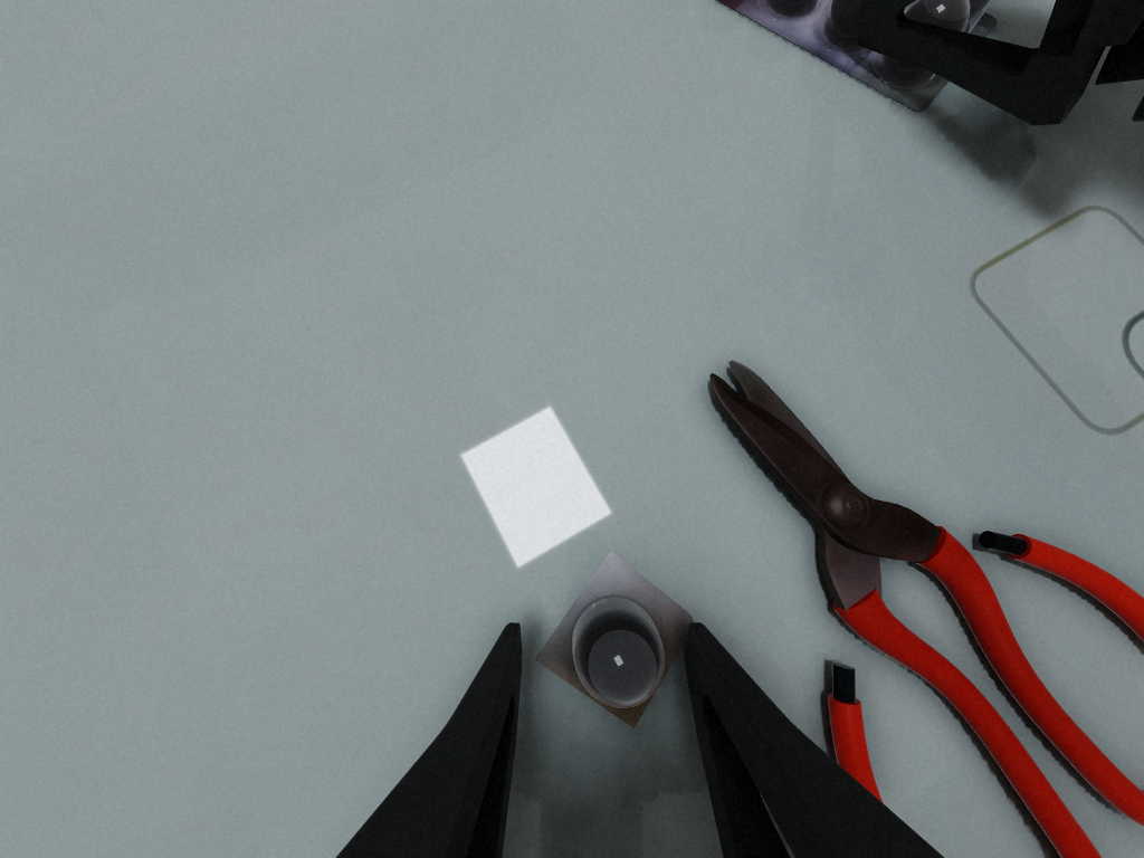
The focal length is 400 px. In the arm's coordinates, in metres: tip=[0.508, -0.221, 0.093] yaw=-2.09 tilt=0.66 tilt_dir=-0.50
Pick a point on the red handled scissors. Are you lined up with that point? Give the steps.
Red handled scissors: pixel (838, 513)
Spot straight below the gripper: (600, 624)
Error right in the image ≈ 0.069 m
Error up in the image ≈ 0.032 m
Image right, in the arm's axes = (cos(yaw), sin(yaw)) = (cos(-2.09), sin(-2.09)) = (-0.496, -0.868)
Image up, in the arm's axes = (-sin(yaw), cos(yaw)) = (0.868, -0.496)
Move = error right · image right + error up · image up = 0.069 · (-0.496, -0.868) + 0.032 · (0.868, -0.496) = (-0.006, -0.076) m
Target = tip + move = (0.508, -0.221) + (-0.006, -0.076) = (0.502, -0.297) m
Distance to move = √((-0.006)² + (-0.076)²) = 0.076 m
Lined up (within 0.02 m)? 0.076 ≥ 0.02, so no
